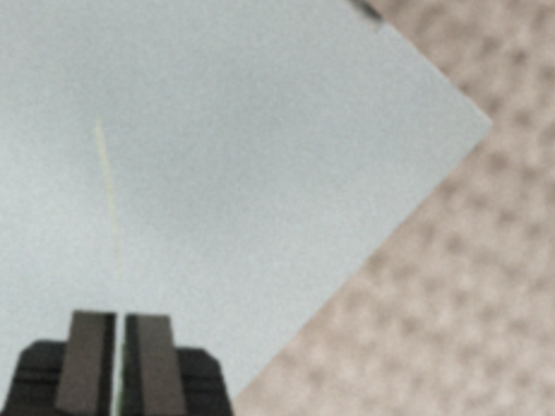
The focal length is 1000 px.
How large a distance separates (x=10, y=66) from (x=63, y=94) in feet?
0.038

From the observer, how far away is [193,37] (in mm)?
190

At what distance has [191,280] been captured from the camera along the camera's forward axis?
20.3 centimetres

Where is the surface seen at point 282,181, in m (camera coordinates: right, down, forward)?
(0.001, -0.005, 0.200)

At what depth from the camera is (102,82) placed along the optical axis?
19.0 cm

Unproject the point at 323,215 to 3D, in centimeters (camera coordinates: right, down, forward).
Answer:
(0.9, 0.1, 20.3)

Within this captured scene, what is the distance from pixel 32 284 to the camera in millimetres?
199

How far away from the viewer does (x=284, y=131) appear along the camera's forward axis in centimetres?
19.7

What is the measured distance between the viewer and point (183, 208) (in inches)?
7.82

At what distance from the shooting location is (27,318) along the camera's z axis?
0.200 meters

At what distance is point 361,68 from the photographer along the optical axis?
0.643 feet

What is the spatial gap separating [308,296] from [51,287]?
52 millimetres

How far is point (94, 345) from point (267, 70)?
7.5 cm

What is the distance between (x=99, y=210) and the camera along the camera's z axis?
19.6cm

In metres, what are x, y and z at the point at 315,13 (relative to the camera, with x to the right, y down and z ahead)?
(0.007, -0.037, 0.192)
